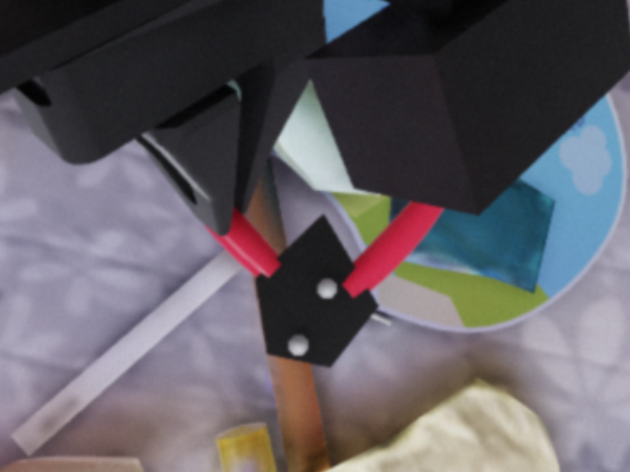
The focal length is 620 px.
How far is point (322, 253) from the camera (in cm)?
20.4
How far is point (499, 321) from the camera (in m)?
0.286
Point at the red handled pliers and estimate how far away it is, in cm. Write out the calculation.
Pixel: (304, 322)
Opposite edges: (323, 214), (327, 367)
Size in pixels = √((327 − 323)² + (367 − 214)²) = 153 px
Physical size ≈ 5.0 cm
Distance from the camera = focal length × physical size / size in pixels = 620 × 5.0 / 153 = 20.3 cm
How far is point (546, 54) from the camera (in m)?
0.081
